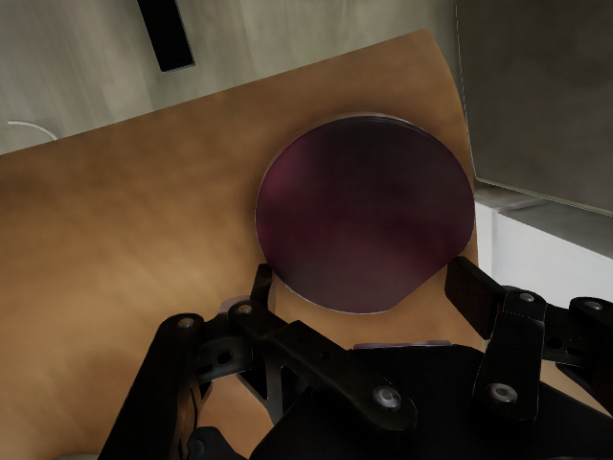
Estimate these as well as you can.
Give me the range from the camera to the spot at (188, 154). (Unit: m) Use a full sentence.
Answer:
The spot at (188, 154) sits 0.154 m from the camera.
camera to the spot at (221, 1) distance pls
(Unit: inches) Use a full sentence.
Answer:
Seen from the camera, the spot at (221, 1) lies at a depth of 25.0 in.
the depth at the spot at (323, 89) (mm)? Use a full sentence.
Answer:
Along the camera's viewing axis, the spot at (323, 89) is 156 mm out.
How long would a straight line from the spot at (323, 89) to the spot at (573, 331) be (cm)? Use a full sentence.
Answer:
Between the spot at (323, 89) and the spot at (573, 331), the distance is 13.8 cm.
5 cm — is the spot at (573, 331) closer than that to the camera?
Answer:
No
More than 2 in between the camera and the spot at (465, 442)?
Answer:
Yes
